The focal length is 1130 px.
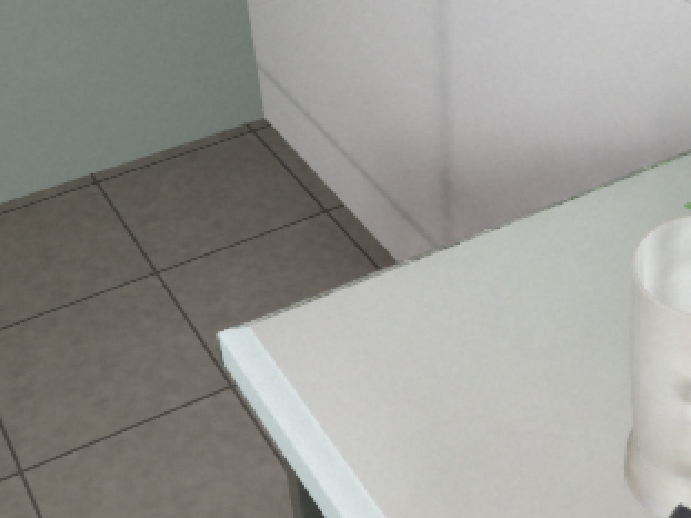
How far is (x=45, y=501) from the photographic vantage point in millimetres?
2155

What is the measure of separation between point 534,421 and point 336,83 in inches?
66.10

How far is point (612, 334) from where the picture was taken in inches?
44.40

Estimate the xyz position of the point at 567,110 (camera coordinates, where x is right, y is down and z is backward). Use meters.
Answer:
(0.345, -0.230, -1.759)

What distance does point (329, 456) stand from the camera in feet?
3.36

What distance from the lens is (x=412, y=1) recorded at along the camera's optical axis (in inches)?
83.59

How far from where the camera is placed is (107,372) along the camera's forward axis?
2429mm

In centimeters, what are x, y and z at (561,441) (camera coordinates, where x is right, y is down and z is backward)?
(19.8, 16.7, -102.0)

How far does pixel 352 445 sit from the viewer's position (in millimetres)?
1036

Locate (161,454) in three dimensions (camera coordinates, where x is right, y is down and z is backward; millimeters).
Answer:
(-364, 387, -2227)

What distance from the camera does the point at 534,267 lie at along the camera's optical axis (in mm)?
1221

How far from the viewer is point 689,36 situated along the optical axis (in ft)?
4.72

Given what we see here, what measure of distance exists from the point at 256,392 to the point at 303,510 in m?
0.24

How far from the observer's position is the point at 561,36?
1.71 meters

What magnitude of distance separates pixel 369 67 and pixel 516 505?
157.3 centimetres
